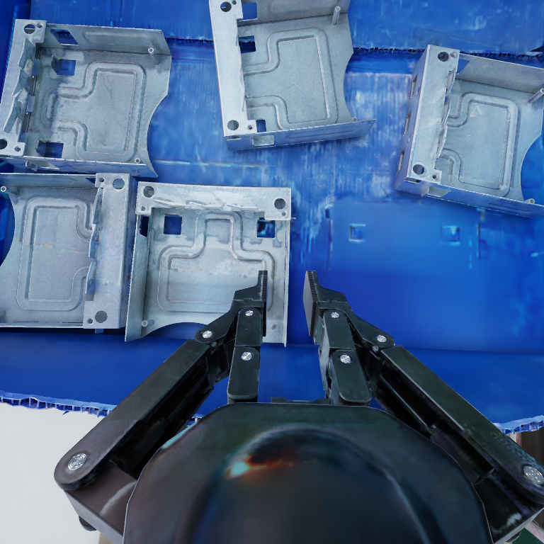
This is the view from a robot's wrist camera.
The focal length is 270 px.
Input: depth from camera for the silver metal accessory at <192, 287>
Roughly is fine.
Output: about 0.21 m
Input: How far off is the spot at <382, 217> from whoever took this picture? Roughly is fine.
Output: about 0.22 m
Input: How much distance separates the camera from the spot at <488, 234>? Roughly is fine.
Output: about 0.21 m
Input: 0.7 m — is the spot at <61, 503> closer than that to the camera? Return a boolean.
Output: true
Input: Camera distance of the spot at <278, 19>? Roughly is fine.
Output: about 0.22 m
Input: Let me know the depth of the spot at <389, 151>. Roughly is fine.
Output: about 0.22 m
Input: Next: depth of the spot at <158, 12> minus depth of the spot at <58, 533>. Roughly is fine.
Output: about -0.18 m
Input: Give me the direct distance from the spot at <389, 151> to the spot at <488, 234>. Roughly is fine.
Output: about 0.10 m
